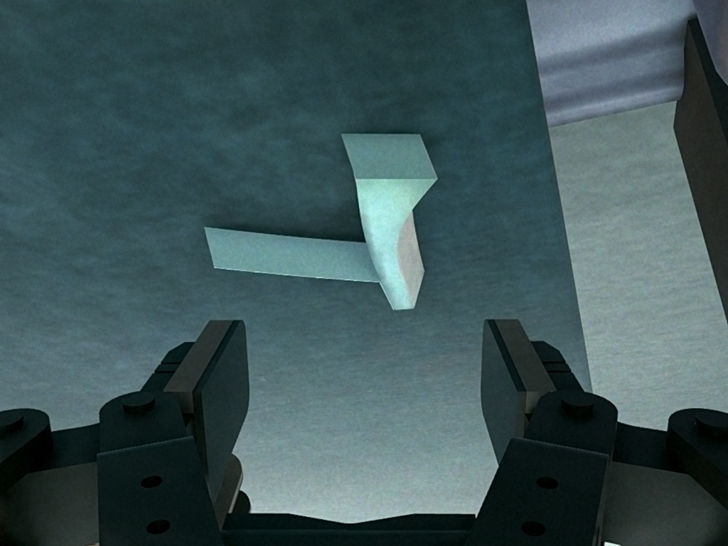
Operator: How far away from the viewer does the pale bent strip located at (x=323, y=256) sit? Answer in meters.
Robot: Roughly 0.235 meters
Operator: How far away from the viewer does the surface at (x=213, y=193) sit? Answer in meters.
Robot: Roughly 0.216 meters
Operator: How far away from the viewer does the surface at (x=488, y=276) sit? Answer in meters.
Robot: Roughly 0.262 meters
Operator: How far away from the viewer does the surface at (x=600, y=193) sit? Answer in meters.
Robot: Roughly 1.457 meters
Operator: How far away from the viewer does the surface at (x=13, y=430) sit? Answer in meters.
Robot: Roughly 0.107 meters
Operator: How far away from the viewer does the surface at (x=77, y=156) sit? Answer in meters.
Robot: Roughly 0.200 meters
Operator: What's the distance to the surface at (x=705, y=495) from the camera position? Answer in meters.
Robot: Roughly 0.103 meters
